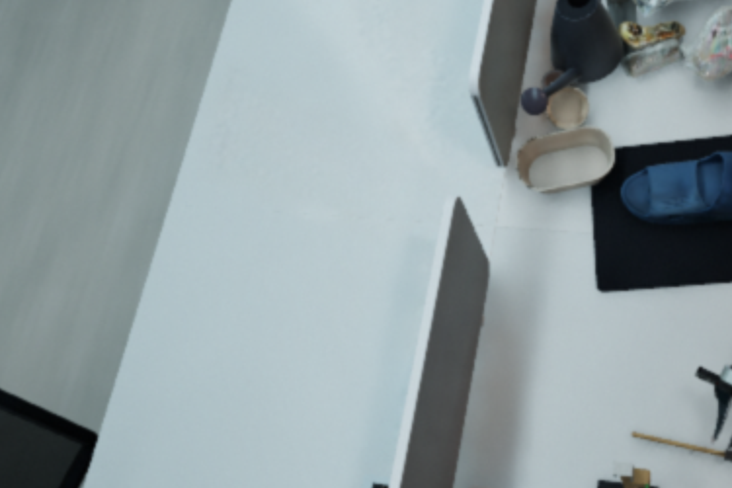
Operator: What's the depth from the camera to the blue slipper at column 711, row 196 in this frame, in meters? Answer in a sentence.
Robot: The distance between the lens and the blue slipper at column 711, row 196 is 2.0m.
